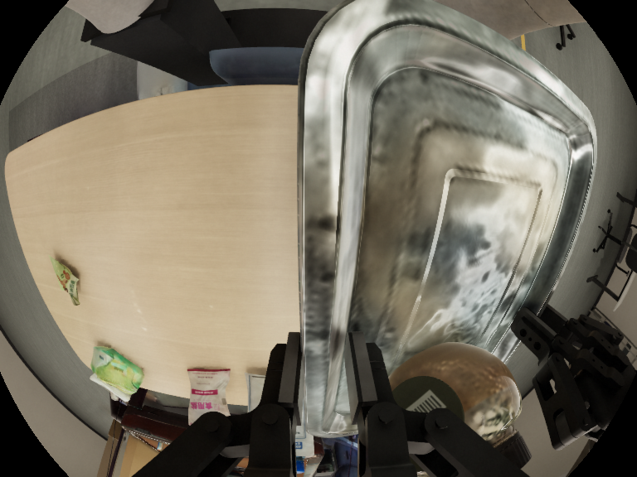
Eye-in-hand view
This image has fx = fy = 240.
what is distance of the small green snack bag at column 64, row 273 to the camera
27.2 cm
For the green tissue pack at column 103, row 358 and pixel column 376, row 320, which is farther from the camera?
the green tissue pack at column 103, row 358
Which is the more distant of pixel column 423, row 36 and pixel column 370, row 258?
pixel column 370, row 258
Please report how much more distance separates the camera from pixel column 229, row 205 than from pixel column 305, row 405.
18.3 cm
Say the depth of pixel column 569, row 144.
7.7 cm
Say the depth of pixel column 471, row 411.
7.2 cm
In the actual world, the small green snack bag at column 64, row 273 is how far from the green tissue pack at column 103, row 358?
23.0 cm
